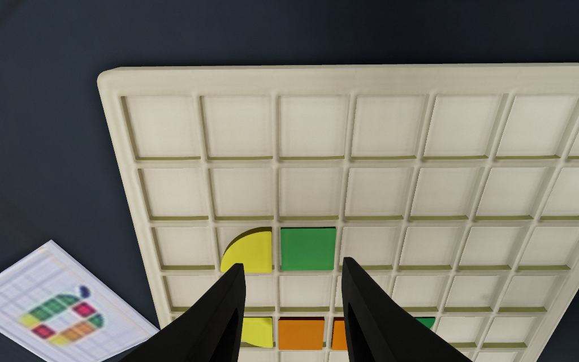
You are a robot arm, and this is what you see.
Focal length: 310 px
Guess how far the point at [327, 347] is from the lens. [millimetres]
177 millimetres.
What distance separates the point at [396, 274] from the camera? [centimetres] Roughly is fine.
15 centimetres.
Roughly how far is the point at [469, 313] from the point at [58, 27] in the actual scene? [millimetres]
222 millimetres.
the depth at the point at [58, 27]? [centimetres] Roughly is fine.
11 centimetres.
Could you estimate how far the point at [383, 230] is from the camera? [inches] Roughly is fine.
6 inches.
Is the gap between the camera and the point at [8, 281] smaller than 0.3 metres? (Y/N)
Y.
